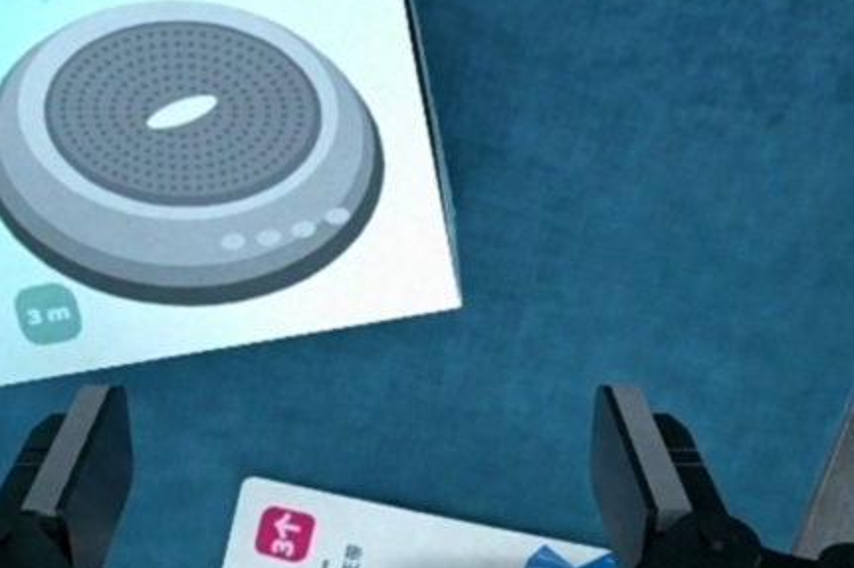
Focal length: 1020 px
**Work out how much the end effector should move sideways and vertically to point at the point at (x=104, y=8). Answer in centimeters. Number only. Use signs: + is right and up.**
-6.7, 5.6

**Say whether the point at (x=488, y=551) is less than 12 centimetres from the pincer tips.**
no

**what depth is the point at (x=104, y=8) at
Answer in centimeters. Number only.**
26.1

